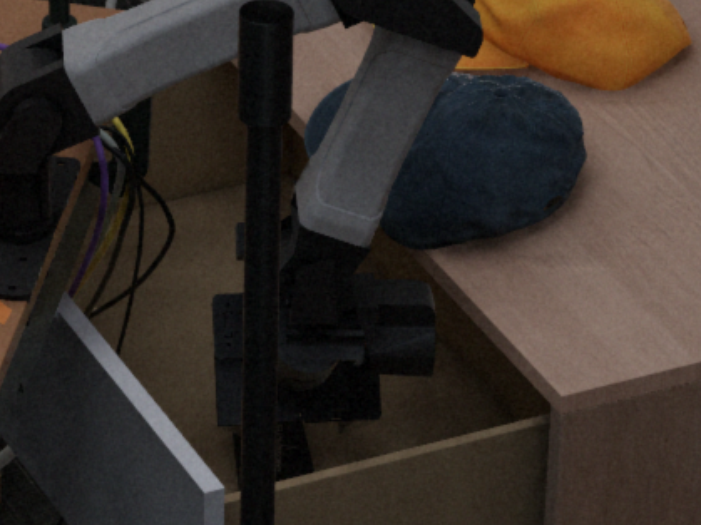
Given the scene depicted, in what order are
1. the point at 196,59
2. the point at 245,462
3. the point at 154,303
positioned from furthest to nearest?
1. the point at 154,303
2. the point at 196,59
3. the point at 245,462

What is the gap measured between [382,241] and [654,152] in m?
0.28

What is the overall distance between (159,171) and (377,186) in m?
0.60

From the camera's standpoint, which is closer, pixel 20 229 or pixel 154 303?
pixel 20 229

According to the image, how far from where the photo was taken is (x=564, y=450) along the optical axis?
365.5 centimetres

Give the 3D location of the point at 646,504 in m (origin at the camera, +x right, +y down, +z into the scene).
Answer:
(0.222, 0.181, 3.719)

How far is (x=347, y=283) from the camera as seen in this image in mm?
3683

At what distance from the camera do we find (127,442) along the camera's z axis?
367.0 cm

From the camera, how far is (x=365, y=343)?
144.51 inches

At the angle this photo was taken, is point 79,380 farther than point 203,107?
No

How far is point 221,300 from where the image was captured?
3.79 meters

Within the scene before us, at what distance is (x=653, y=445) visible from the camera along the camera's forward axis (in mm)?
3692

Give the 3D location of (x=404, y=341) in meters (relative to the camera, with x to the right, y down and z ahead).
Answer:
(0.040, 0.059, 3.673)

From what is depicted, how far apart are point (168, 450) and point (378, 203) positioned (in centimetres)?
23.6

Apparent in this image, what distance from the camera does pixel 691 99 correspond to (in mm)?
4005

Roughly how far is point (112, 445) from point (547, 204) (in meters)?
0.41

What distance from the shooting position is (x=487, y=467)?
369.1 cm

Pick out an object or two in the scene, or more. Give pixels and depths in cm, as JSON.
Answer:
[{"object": "yellow cap", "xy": [541, 5], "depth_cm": 399.6}]
